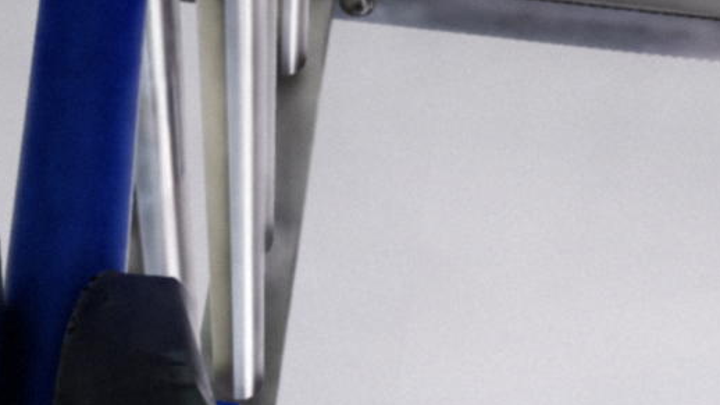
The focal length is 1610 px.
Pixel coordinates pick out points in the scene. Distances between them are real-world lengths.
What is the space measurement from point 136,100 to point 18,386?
2.5 centimetres

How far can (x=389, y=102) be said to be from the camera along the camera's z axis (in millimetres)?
542

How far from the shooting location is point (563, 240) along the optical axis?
0.60 metres

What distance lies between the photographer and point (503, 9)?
442 millimetres

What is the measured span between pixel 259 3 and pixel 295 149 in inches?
6.01

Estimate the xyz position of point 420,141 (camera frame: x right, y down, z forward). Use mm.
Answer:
(21, -21, 558)

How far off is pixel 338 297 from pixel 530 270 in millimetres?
80

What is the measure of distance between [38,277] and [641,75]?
43.1 cm

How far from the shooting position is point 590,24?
1.457ft

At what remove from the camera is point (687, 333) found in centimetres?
64.3

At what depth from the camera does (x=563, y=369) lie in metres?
0.68

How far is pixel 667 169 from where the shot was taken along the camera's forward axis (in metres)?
0.56

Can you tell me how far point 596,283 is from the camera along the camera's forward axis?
24.41 inches

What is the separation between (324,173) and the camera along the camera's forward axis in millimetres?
579

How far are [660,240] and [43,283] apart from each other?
1.656ft

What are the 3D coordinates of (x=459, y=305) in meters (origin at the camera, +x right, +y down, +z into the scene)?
(0.039, 0.041, 0.643)

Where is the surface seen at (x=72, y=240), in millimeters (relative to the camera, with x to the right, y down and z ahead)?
(-19, 2, 106)

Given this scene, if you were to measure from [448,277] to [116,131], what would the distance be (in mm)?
518
